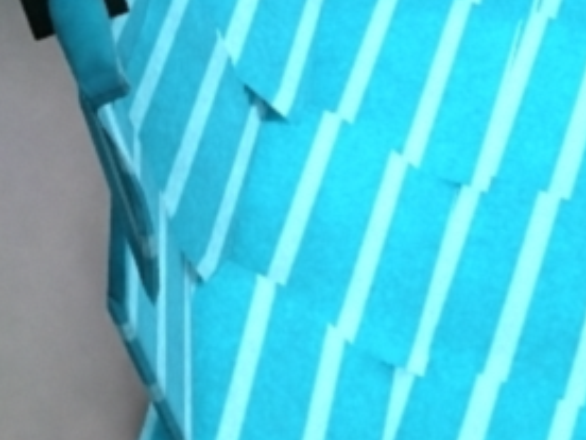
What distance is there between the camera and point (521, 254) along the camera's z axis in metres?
0.614

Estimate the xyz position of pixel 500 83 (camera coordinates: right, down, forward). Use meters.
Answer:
(0.075, -0.049, 0.655)

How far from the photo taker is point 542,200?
62.8 cm

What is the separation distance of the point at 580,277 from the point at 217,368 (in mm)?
135

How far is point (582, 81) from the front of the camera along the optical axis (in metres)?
0.660

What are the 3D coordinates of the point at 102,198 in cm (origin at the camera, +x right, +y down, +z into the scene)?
(-6.5, -0.7, 61.6)

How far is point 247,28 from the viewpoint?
0.627 m

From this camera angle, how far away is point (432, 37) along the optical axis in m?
0.664

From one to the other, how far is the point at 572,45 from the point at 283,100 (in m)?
0.118

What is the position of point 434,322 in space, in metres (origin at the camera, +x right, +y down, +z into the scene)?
(0.046, 0.033, 0.595)

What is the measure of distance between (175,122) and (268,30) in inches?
3.11

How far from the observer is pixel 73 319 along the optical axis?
588 mm

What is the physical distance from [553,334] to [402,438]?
6.5cm

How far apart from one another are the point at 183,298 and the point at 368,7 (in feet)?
0.545

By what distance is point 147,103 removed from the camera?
0.558 meters

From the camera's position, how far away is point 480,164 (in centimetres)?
63.1

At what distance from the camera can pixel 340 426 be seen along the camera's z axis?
562 millimetres

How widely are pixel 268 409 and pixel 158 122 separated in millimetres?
95
